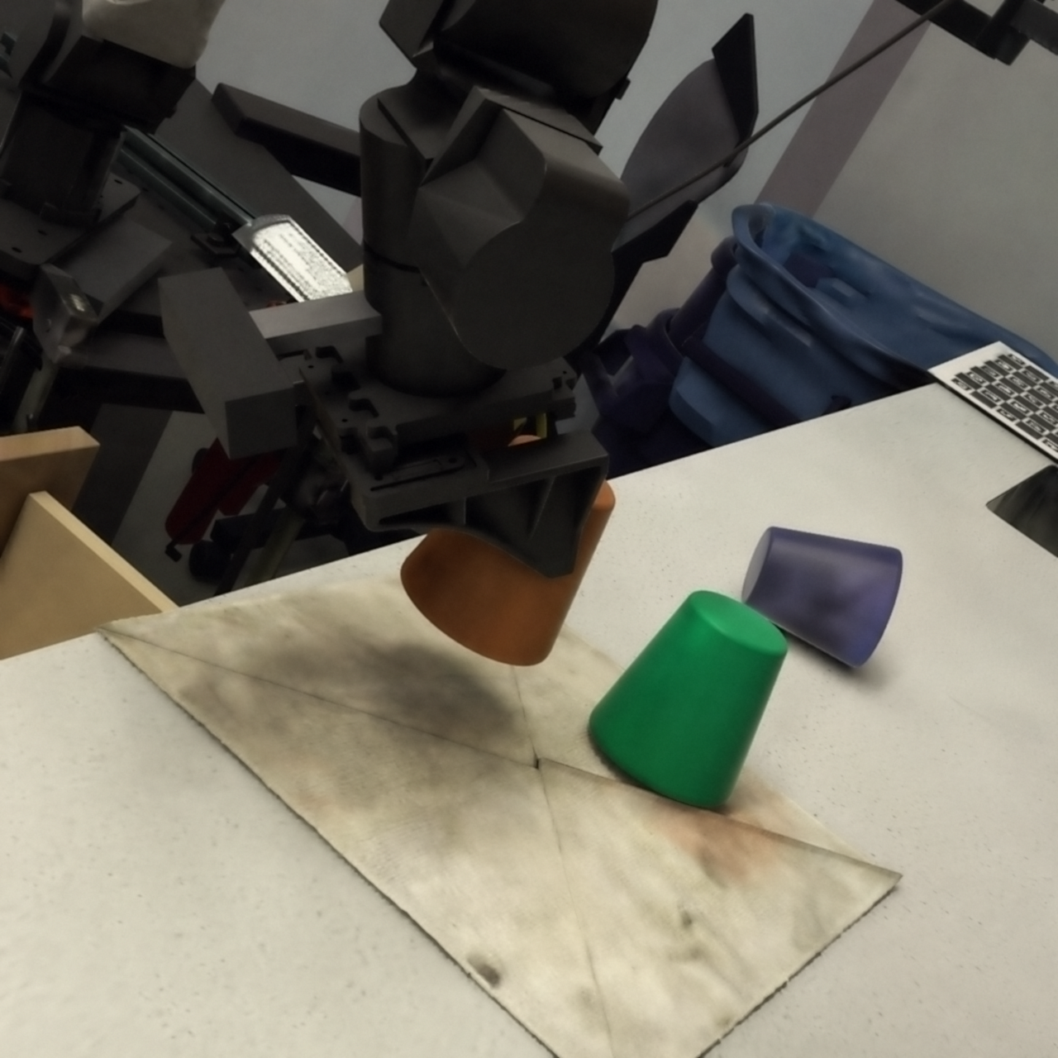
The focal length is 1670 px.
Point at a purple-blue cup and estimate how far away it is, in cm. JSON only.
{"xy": [848, 602], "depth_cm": 99.8}
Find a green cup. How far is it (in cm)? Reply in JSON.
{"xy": [708, 650], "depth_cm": 76.2}
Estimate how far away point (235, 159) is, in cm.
138.8
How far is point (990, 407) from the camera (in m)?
1.841
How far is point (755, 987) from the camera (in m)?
0.691
